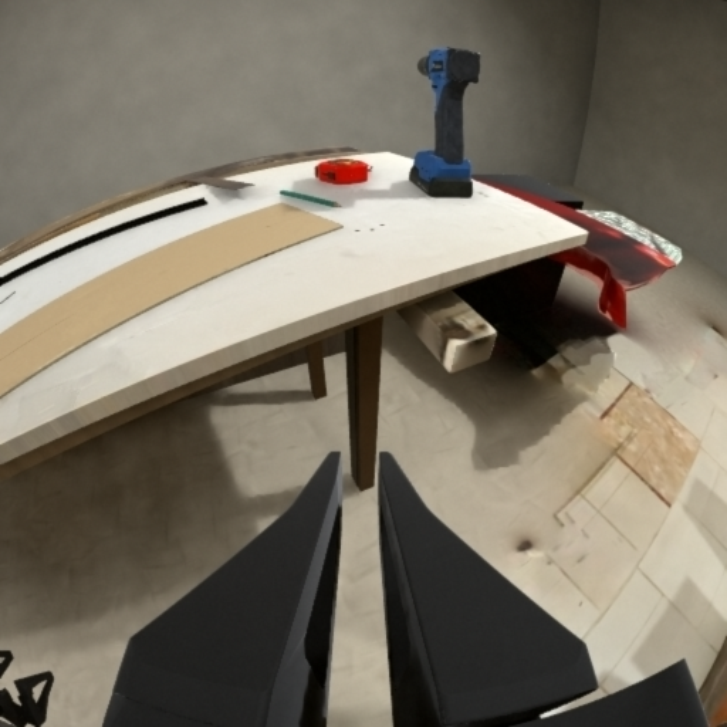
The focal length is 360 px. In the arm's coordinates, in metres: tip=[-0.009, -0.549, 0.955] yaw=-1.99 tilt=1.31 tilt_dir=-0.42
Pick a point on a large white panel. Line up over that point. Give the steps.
Large white panel: at (307, 283)
Spot straight below the gripper: (362, 638)
Gap right in the image ≈ -0.049 m
Gap up in the image ≈ 0.227 m
Image right, in the arm's axes = (cos(yaw), sin(yaw)) = (cos(-1.99), sin(-1.99)) = (-0.407, -0.913)
Image up, in the arm's axes = (-sin(yaw), cos(yaw)) = (0.913, -0.407)
Move = gap right · image right + gap up · image up = -0.049 · (-0.407, -0.913) + 0.227 · (0.913, -0.407) = (0.227, -0.048) m
New position = tip + move = (-0.009, -0.549) + (0.227, -0.048) = (0.218, -0.597) m
Distance to move = √(0.227² + (-0.048)²) = 0.232 m
Lined up before moving (within 0.02 m)? 0.232 ≥ 0.02, so no
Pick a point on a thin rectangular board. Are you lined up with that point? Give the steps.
Thin rectangular board: at (111, 300)
Spot straight below the gripper: (362, 638)
Gap right in the image ≈ -0.253 m
Gap up in the image ≈ 0.212 m
Image right, in the arm's axes = (cos(yaw), sin(yaw)) = (cos(-1.99), sin(-1.99)) = (-0.407, -0.913)
Image up, in the arm's axes = (-sin(yaw), cos(yaw)) = (0.913, -0.407)
Move = gap right · image right + gap up · image up = -0.253 · (-0.407, -0.913) + 0.212 · (0.913, -0.407) = (0.297, 0.145) m
New position = tip + move = (-0.009, -0.549) + (0.297, 0.145) = (0.288, -0.404) m
Distance to move = √(0.297² + 0.145²) = 0.331 m
Lined up (within 0.02 m)? 0.331 ≥ 0.02, so no
